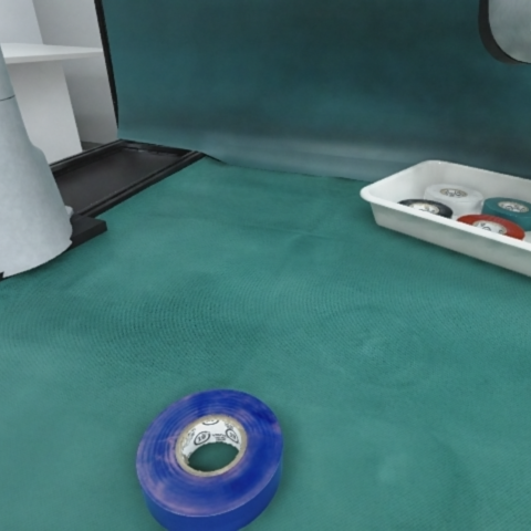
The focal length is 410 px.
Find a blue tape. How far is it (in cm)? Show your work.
Position in the image: (198, 491)
Edge pixels: (136, 460), (282, 460)
Size in pixels = 282 - 136 = 146 px
Physical size ≈ 7.4 cm
Distance from the camera = focal length · physical size / size in pixels = 410 · 7.4 / 146 = 20.8 cm
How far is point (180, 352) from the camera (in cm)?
30.2
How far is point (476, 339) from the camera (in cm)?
32.9
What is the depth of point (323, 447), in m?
0.24
